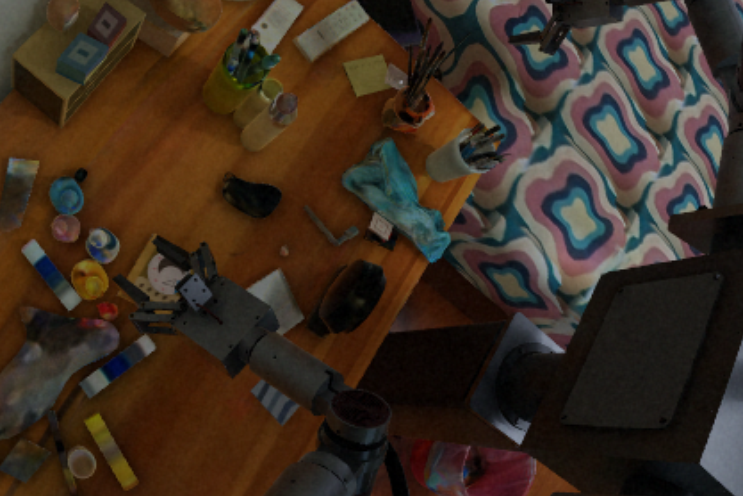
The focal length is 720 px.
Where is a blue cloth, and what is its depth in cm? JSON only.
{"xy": [382, 191], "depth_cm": 107.6}
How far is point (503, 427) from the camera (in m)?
1.03
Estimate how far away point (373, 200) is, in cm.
106.7
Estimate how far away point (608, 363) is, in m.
0.84
